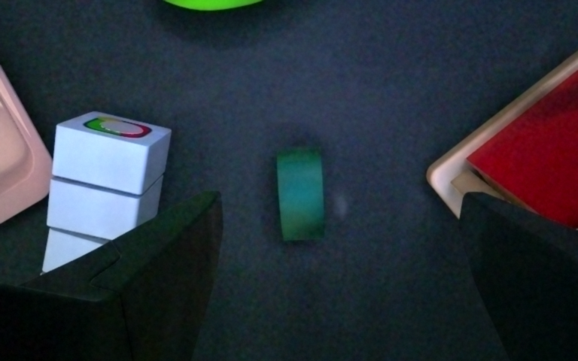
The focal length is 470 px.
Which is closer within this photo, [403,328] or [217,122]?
[217,122]

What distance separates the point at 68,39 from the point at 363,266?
0.175 metres

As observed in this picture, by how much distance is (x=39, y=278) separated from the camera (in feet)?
0.211

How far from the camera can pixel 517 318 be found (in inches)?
3.39

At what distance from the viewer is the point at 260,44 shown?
207 mm

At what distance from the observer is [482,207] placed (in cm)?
9.7

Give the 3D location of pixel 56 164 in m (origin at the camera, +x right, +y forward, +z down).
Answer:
(-0.093, 0.187, -0.006)

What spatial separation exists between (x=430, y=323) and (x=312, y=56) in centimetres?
15.1

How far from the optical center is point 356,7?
20.2 centimetres

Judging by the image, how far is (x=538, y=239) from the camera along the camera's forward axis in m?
0.079

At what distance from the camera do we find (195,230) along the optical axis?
8.8cm

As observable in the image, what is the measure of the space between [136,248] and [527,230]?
0.067 meters

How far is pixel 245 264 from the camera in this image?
23.9cm

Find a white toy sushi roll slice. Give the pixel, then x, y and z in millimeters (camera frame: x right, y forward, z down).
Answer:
(86, 156), at (-80, 186, -9)

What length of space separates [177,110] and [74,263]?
15.5 cm

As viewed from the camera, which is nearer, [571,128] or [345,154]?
[571,128]

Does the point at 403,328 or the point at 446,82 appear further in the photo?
the point at 403,328

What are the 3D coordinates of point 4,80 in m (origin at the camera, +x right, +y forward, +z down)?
(-0.123, 0.202, -0.043)
